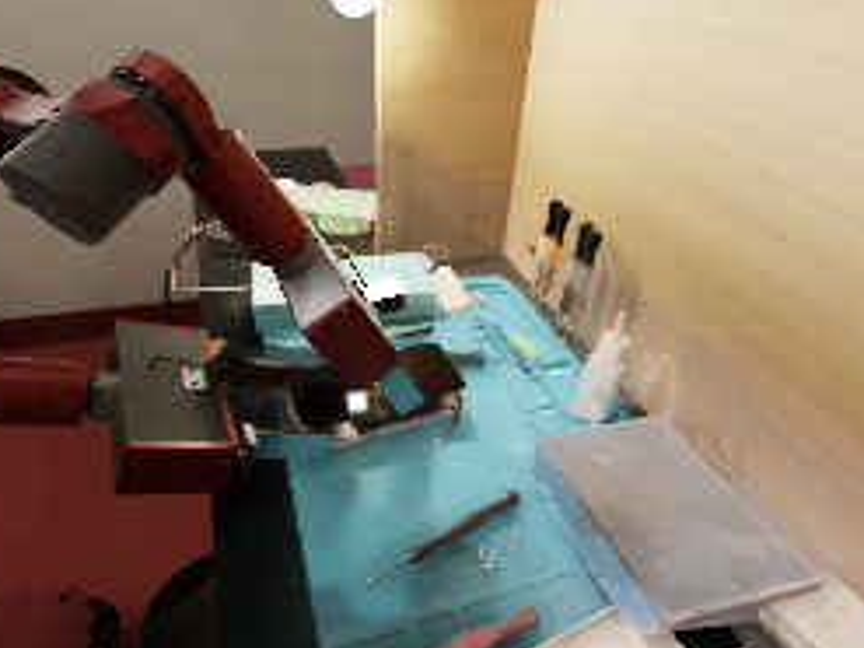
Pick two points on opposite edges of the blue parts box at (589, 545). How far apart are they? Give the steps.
True size ~ 15.9 cm
Edge pixels: (531, 463), (651, 633)
Size in pixels = sqrt((651 - 531)**2 + (633 - 463)**2) = 208 px
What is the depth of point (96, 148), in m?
0.32
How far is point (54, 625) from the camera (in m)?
0.81
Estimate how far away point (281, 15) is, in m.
1.58
